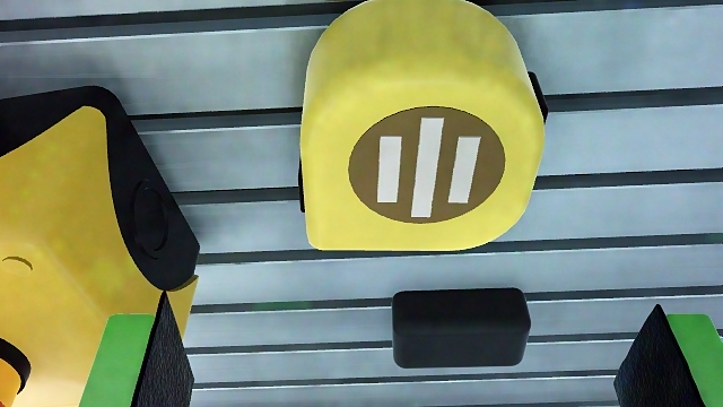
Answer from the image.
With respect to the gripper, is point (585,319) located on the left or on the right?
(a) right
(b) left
(a) right
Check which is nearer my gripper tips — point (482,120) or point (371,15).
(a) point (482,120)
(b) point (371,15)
(a) point (482,120)
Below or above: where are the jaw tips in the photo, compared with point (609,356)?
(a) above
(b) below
(a) above
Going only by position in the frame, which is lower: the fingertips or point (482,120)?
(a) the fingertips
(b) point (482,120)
(a) the fingertips
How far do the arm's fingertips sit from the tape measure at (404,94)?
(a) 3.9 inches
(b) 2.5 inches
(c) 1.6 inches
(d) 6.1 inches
(c) 1.6 inches
